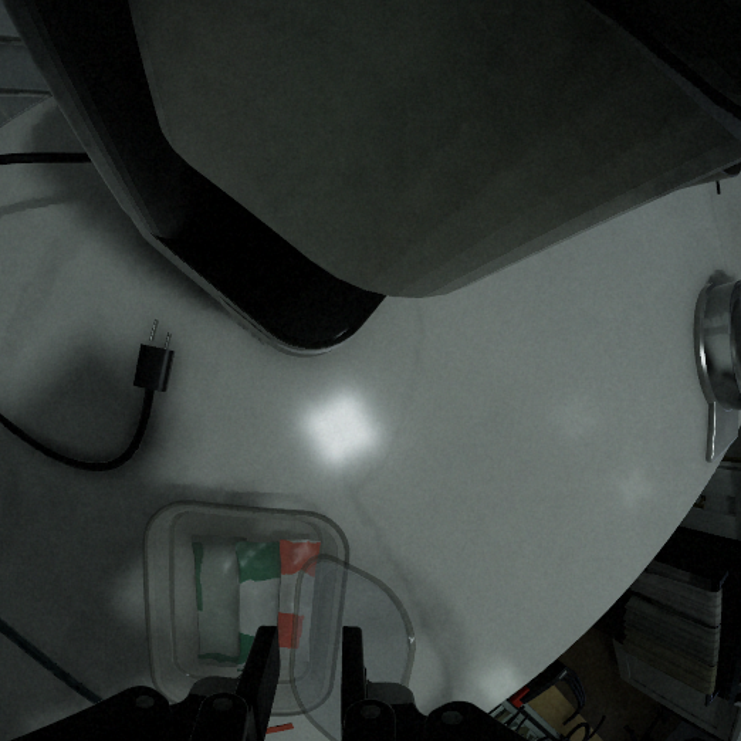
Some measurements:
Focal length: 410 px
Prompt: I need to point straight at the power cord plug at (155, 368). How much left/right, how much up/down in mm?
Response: left 93 mm, up 96 mm

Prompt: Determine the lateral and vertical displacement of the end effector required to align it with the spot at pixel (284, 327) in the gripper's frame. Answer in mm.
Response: left 18 mm, up 117 mm

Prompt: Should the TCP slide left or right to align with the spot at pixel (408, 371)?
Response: right

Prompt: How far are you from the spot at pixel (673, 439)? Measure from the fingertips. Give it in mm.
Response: 413 mm

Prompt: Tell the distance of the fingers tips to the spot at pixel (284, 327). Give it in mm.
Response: 144 mm

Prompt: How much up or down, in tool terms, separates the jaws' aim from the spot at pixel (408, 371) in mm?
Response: up 96 mm

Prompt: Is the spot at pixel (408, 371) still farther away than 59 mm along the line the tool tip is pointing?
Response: yes

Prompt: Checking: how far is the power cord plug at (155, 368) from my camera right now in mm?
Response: 212 mm

